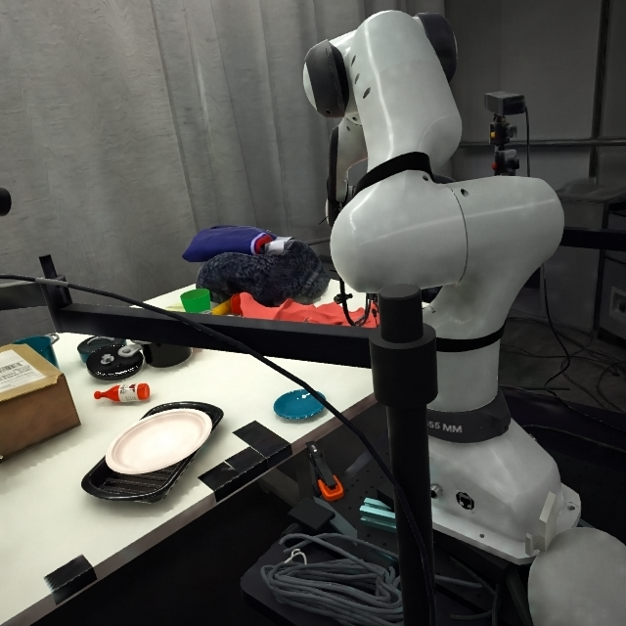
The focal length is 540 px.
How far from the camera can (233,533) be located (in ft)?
5.845

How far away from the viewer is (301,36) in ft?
7.158

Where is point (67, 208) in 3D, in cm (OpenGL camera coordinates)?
(-76.2, 32.4, -169.0)

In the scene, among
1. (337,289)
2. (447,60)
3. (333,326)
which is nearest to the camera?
(333,326)

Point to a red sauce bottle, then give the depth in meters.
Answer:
(116, 391), 1.089 meters

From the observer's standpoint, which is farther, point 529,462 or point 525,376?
point 525,376

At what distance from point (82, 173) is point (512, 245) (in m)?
1.510

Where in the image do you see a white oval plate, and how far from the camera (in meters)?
(134, 451), 0.899 meters

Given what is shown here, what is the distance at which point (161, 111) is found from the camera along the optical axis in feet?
5.963

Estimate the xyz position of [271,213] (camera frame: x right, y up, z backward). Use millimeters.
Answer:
(-172, 411, -2252)

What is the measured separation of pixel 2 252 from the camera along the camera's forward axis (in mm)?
1599

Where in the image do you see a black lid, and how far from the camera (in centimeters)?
(118, 357), 123.1 centimeters

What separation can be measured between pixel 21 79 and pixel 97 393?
39.51 inches

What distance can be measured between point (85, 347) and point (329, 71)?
0.911 meters

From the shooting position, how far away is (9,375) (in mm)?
1009

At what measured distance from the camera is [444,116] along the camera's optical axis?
1.937 ft

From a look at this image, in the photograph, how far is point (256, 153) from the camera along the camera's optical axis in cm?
214.5

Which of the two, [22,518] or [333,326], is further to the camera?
[22,518]

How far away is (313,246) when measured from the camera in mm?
2487

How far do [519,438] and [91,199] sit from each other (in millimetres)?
1532
